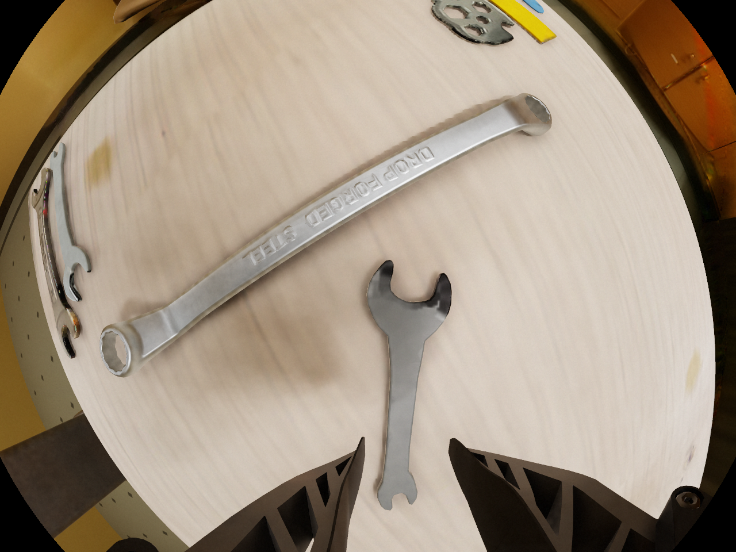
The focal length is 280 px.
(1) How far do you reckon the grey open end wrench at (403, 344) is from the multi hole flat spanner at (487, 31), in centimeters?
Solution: 17 cm or so.
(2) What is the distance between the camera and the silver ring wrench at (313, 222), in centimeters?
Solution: The camera is 10 cm from the silver ring wrench at (313, 222).
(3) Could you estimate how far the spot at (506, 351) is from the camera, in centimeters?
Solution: I'd say 11 cm.
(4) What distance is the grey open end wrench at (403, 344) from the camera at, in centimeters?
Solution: Somewhere near 10 cm.
